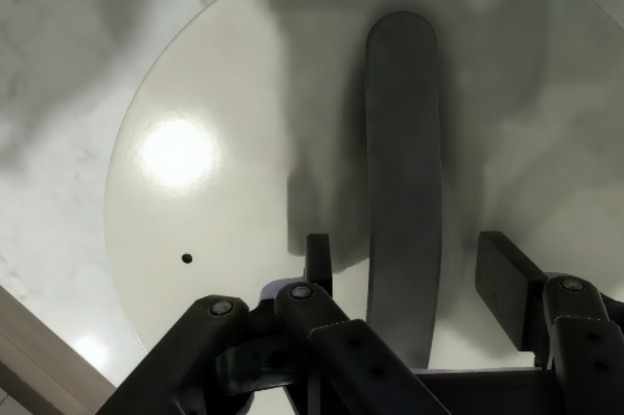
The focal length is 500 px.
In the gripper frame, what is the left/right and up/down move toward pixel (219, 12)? left: 5.9 centimetres, then up: 7.8 centimetres
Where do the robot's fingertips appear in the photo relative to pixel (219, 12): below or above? below
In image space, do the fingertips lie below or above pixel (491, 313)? above
